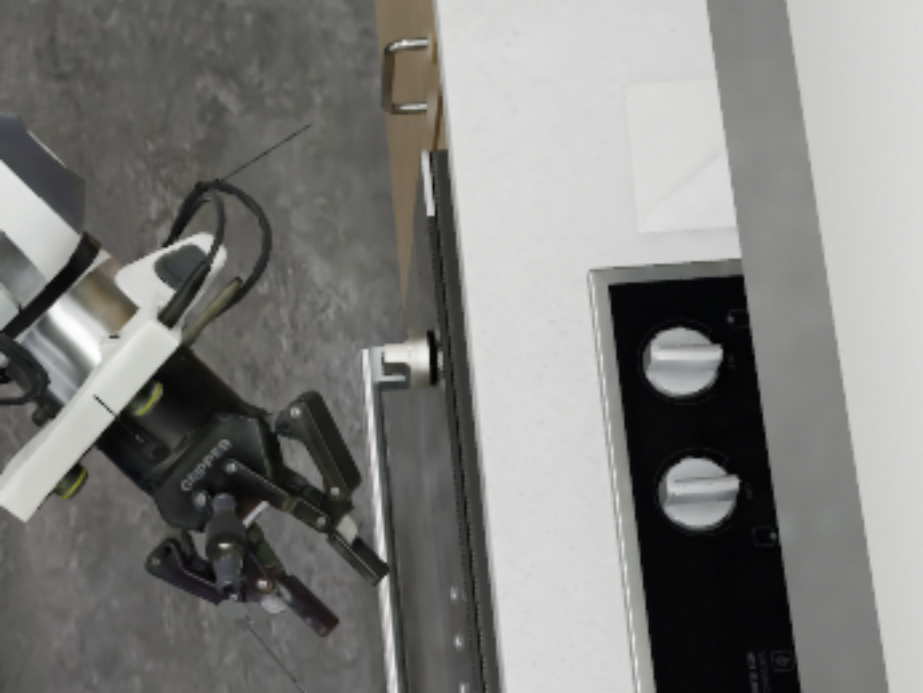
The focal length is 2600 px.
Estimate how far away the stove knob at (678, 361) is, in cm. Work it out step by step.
Real size: about 4.2 cm
Edge pixels: (648, 346), (714, 379)
Size in the image = sqrt((714 - 648)^2 + (379 - 346)^2) = 74 px
Distance = focal length * real size / size in the image = 2600 * 4.2 / 74 = 147.6 cm
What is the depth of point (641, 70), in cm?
148.8
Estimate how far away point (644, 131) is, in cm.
147.4
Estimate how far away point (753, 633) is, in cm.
137.6
